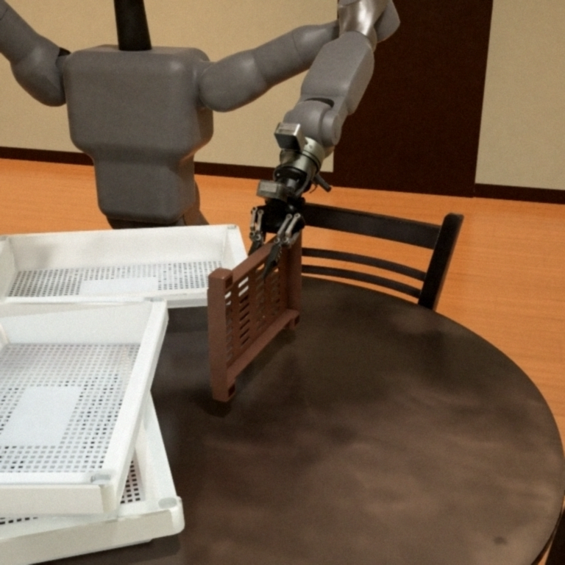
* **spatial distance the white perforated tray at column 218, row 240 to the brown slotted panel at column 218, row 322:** 0.56 m.
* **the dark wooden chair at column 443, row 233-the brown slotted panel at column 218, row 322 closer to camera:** The brown slotted panel.
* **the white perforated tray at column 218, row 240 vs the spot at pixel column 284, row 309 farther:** The white perforated tray at column 218, row 240.
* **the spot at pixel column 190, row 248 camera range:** 1.70 m.
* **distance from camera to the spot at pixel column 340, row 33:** 1.53 m.
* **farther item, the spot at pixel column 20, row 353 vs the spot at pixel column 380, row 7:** The spot at pixel column 380, row 7.
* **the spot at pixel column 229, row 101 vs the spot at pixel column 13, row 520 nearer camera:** The spot at pixel column 13, row 520.
